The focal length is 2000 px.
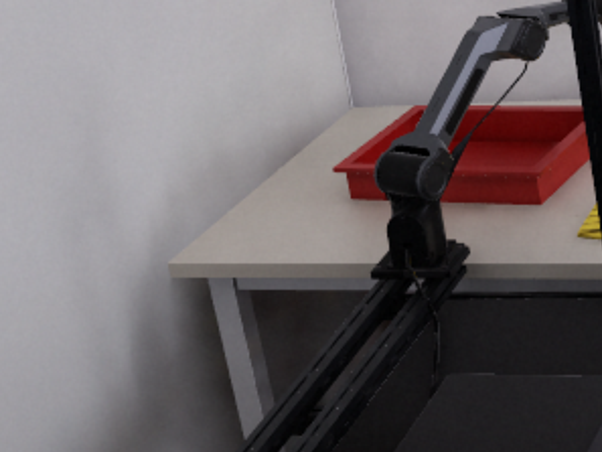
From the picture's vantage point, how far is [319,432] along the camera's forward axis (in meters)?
2.471

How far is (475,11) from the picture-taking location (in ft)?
11.583

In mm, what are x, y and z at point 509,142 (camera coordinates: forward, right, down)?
(3358, 352, -141)

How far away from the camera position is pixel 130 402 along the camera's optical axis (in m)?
3.074

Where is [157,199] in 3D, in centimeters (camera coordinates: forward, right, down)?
(313.3, -22.4, -4.1)

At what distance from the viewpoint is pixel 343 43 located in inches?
144.56

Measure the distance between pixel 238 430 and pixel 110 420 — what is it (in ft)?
1.258

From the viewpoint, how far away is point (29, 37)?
2.839 m

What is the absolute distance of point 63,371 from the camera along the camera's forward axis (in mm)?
2920

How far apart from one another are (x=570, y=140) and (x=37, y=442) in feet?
3.136

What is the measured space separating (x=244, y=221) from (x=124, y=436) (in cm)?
42.4

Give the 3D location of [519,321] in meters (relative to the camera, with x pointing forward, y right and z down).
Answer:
(2.715, 0.299, 0.130)

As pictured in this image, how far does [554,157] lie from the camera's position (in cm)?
308.8

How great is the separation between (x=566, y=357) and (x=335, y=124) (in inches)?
45.38

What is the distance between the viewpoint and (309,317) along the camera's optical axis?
11.735 ft

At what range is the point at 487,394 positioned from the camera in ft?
7.794

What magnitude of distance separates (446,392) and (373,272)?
50.3 centimetres

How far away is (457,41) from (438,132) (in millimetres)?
738
